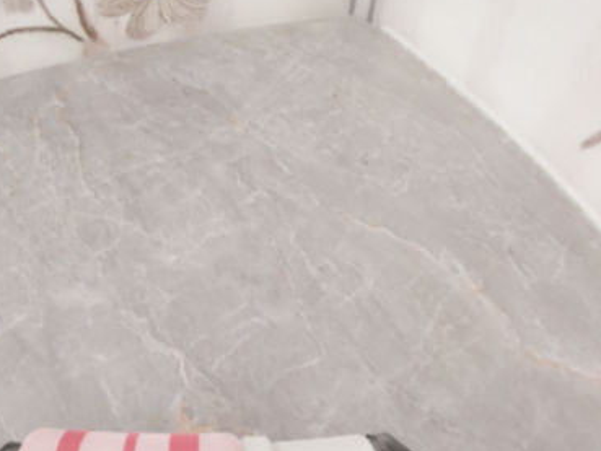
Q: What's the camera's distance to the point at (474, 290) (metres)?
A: 0.240 m or so.
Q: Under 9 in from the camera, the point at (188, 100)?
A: No.
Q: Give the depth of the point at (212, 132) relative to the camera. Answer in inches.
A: It's 11.3 in away.
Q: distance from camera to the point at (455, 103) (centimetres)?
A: The camera is 35.4 cm from the point at (455, 103).
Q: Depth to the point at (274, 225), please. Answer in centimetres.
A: 24.7 cm, roughly.
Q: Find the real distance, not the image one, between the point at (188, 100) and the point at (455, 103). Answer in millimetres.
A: About 199 mm.
